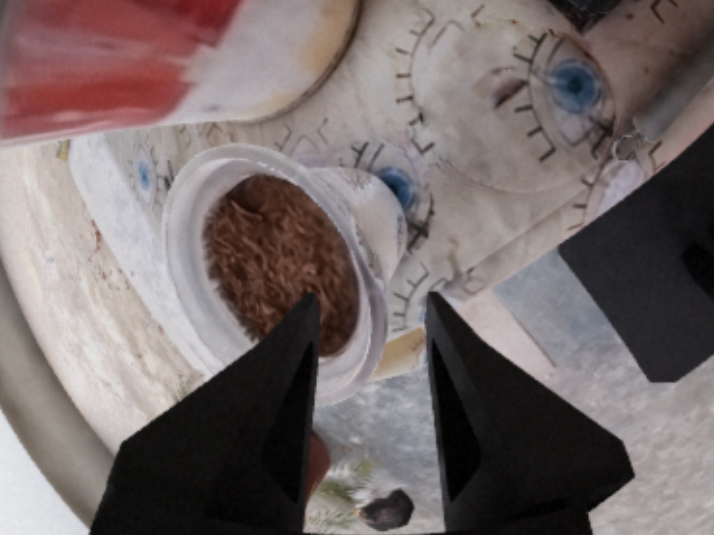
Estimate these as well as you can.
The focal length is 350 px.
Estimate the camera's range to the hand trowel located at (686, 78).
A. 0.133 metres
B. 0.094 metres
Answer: B.
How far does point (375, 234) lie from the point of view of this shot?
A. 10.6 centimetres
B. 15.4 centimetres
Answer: B.
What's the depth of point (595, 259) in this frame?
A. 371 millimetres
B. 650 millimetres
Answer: B.
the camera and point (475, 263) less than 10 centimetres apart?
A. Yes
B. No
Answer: B.
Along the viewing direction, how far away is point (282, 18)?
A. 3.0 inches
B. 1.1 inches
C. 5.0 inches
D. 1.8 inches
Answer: C.
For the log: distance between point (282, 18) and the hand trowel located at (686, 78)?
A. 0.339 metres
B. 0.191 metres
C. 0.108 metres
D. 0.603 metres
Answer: B.
